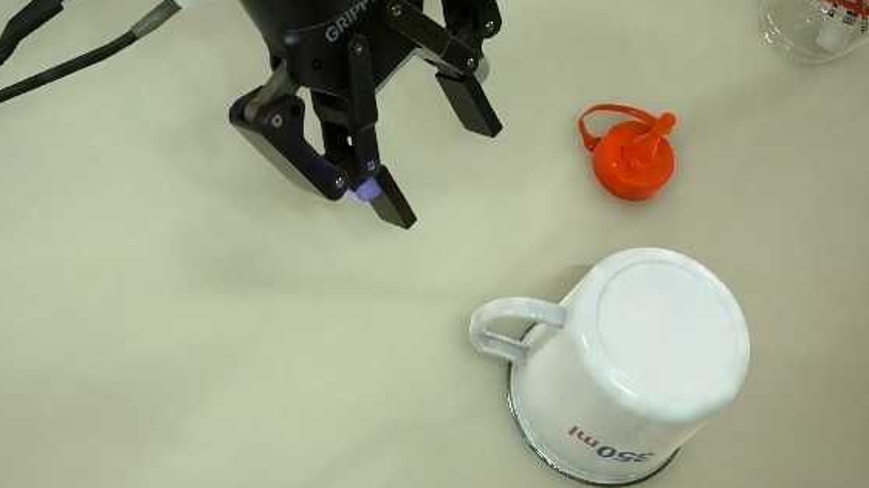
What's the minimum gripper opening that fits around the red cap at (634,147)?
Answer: 4.4 centimetres
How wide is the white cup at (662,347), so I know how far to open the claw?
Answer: 12.4 centimetres
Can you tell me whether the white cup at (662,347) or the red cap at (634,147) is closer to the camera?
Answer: the white cup
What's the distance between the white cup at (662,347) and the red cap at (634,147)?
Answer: 15.9 centimetres
